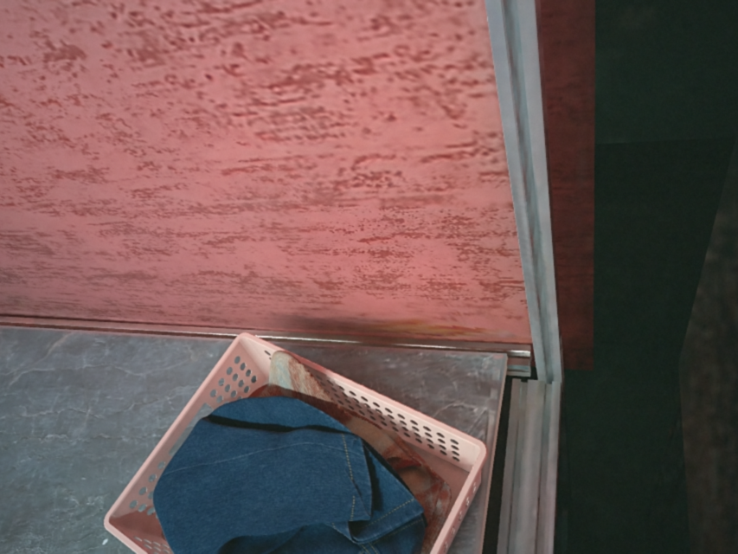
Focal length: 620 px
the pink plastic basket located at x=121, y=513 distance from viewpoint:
689 mm
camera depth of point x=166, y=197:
660 mm
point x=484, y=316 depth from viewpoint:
736 mm
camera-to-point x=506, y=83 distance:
418 mm
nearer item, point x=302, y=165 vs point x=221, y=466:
Point x=302, y=165
